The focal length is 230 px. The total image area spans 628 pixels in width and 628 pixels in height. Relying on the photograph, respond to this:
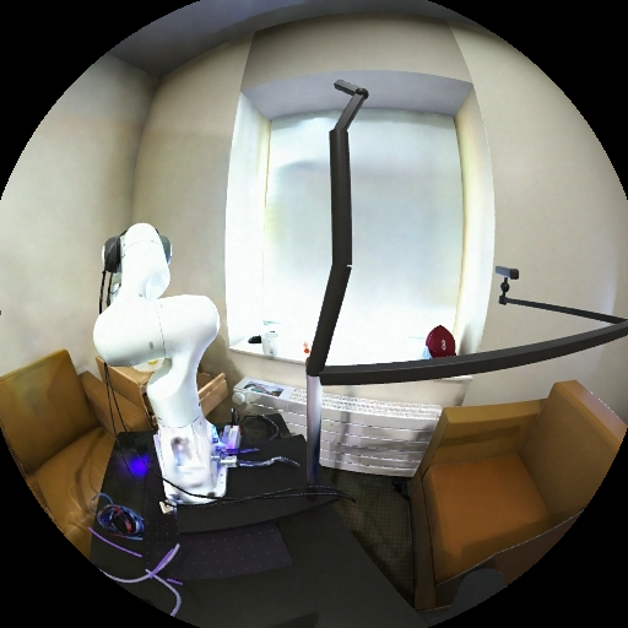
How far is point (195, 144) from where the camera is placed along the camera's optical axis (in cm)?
95.7

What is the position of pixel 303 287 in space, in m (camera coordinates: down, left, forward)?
(-0.159, 0.063, 1.380)

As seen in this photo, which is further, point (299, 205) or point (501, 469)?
point (299, 205)

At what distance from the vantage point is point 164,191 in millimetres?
1081

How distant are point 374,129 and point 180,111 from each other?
1.284 metres

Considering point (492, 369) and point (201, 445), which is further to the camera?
point (201, 445)

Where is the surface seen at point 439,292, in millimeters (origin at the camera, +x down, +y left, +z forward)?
(-122, -715, 1172)

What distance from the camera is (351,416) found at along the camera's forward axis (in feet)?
3.123

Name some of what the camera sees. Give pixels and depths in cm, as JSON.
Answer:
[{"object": "maroon cap", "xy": [447, 346], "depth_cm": 97.4}]

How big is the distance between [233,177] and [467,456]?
1.787 meters

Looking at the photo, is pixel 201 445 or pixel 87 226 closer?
pixel 201 445

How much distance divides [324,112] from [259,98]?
16.69 inches

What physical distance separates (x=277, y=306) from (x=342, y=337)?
1.494 feet

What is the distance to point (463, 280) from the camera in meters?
1.104

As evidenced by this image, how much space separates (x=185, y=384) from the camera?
36.8 cm

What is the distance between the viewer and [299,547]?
0.939ft

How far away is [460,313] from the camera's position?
112.0 centimetres

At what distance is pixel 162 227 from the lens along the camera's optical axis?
114.0cm
